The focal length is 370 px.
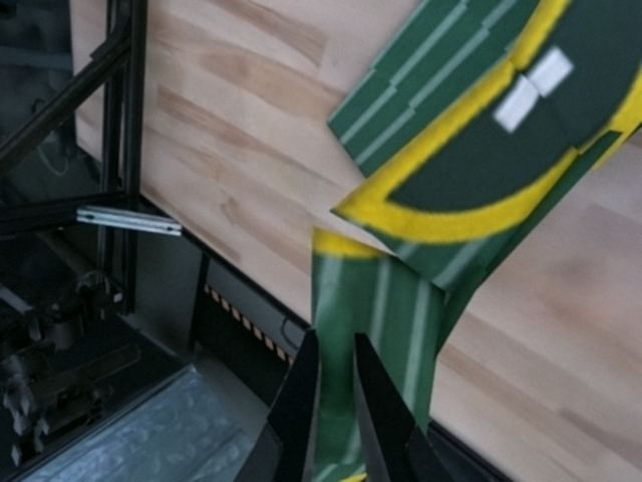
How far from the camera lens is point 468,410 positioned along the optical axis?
1.239 ft

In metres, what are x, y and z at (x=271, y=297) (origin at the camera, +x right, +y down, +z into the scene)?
(-0.068, 0.077, 0.500)

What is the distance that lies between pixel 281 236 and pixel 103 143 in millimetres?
359

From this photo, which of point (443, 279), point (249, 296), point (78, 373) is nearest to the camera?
point (443, 279)

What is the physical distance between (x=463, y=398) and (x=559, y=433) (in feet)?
0.273

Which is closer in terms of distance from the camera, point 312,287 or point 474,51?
point 312,287

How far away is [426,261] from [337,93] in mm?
250

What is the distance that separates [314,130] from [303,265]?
161 mm

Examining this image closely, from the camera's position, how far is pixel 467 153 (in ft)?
0.484

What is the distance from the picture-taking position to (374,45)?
32.4 centimetres

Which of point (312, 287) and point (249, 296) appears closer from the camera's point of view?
point (312, 287)

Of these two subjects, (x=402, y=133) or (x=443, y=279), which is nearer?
(x=443, y=279)

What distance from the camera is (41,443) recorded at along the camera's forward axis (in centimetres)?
51.6

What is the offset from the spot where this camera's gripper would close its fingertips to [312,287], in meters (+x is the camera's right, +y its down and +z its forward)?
(-0.008, -0.017, 0.012)

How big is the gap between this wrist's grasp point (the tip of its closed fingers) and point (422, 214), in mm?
67

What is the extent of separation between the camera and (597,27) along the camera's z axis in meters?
0.141

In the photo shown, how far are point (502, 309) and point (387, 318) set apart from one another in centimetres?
22.1

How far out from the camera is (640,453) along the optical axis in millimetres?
300

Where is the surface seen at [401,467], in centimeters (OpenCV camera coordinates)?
(1.7, 4.7, 7.7)

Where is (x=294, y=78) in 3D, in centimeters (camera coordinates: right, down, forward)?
(-2.8, -16.8, 38.0)

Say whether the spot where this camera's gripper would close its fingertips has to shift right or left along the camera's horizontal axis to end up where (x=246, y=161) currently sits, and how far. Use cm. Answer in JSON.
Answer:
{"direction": "left", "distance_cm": 9.8}

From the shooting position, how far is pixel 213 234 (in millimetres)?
530

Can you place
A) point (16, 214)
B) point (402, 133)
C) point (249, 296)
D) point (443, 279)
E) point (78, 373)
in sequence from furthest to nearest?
point (249, 296)
point (78, 373)
point (16, 214)
point (402, 133)
point (443, 279)

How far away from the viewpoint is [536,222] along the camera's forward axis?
0.159 meters

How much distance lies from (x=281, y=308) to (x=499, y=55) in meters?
0.373

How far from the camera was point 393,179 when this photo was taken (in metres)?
0.146

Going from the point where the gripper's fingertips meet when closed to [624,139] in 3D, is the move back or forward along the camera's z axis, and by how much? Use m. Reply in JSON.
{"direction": "forward", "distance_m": 0.032}
